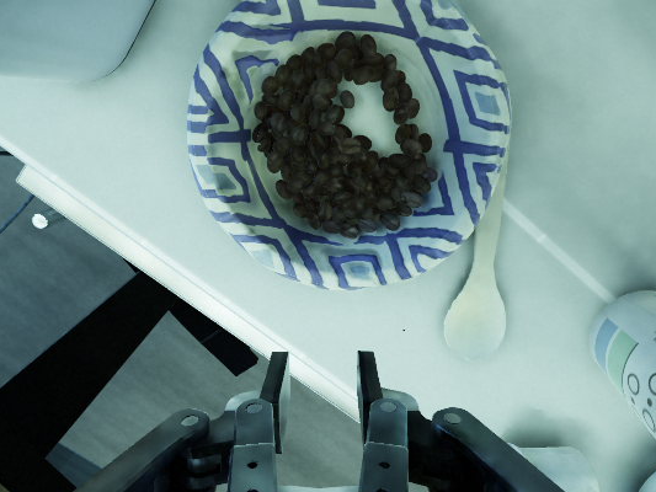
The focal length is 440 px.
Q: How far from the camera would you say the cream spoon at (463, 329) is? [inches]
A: Close to 10.7 in.
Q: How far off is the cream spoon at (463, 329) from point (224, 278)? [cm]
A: Somewhere around 14.9 cm.
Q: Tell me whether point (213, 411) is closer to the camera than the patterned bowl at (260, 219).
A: No.
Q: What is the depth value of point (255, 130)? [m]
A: That's 0.231 m.
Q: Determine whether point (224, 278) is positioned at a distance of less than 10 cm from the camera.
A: No.
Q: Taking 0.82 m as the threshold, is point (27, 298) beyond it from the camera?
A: Yes.
